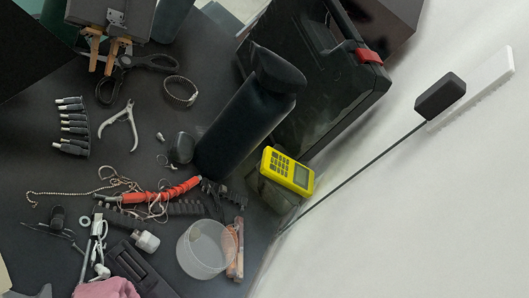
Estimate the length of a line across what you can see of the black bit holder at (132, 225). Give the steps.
Physical size ≈ 9.0 cm
Edge pixels: (93, 208), (152, 229)
Size in pixels = sqrt((152 - 93)^2 + (229 - 208)^2) = 63 px
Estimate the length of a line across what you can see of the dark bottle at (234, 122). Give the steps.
Physical size ≈ 8.0 cm
Edge pixels: (220, 111), (260, 142)
Size in pixels = sqrt((260 - 220)^2 + (142 - 111)^2) = 51 px
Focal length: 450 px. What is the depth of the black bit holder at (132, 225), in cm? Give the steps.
Depth = focal length * physical size / size in pixels = 450 * 9.0 / 63 = 64.3 cm
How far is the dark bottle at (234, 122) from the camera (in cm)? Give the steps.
Depth = focal length * physical size / size in pixels = 450 * 8.0 / 51 = 70.6 cm
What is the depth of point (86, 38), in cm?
161.5
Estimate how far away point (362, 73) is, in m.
0.736
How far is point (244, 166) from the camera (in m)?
0.851
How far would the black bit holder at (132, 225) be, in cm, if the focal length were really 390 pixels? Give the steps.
Depth = focal length * physical size / size in pixels = 390 * 9.0 / 63 = 55.7 cm
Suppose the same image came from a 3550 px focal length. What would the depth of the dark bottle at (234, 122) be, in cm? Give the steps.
Depth = focal length * physical size / size in pixels = 3550 * 8.0 / 51 = 556.9 cm
